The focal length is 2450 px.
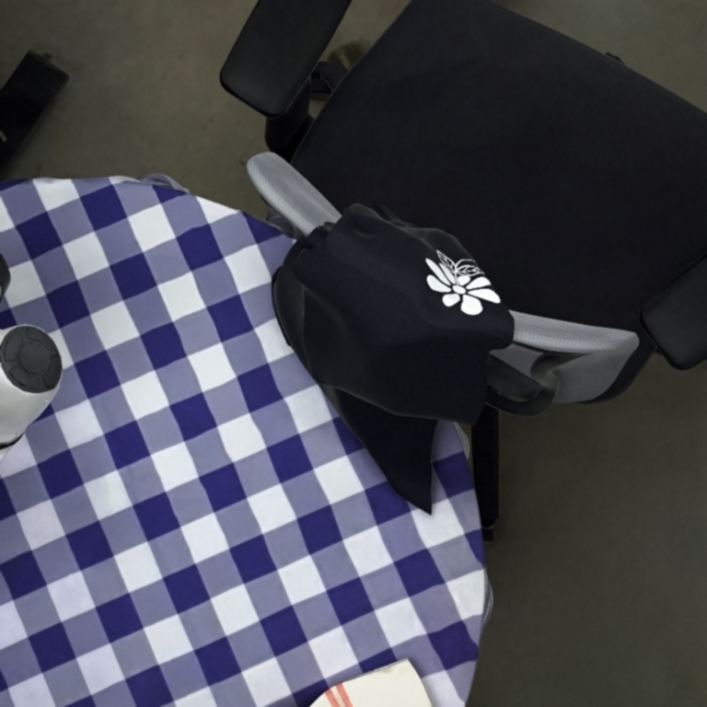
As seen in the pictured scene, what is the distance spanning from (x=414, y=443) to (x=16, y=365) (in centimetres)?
51.4

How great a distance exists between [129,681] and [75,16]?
1.258 m

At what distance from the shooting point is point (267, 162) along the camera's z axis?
2497 mm

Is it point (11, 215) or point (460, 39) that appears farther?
point (460, 39)

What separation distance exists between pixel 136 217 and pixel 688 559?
42.79 inches

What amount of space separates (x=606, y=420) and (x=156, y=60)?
838 millimetres

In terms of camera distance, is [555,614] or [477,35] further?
[555,614]

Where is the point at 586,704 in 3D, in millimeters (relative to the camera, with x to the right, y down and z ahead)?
(326, 491, 3425)

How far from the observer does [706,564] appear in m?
3.463

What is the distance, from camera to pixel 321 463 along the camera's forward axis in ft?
8.971

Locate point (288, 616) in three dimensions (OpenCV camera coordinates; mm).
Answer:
(-72, 290, 2704)

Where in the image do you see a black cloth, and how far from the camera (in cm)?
(362, 342), 242.1 cm

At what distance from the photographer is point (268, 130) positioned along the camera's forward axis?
3.074 metres

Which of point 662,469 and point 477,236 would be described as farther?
point 662,469

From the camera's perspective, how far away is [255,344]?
9.045 feet

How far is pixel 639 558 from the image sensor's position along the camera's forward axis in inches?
136.35

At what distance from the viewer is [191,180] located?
355.5cm

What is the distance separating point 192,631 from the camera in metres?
2.700
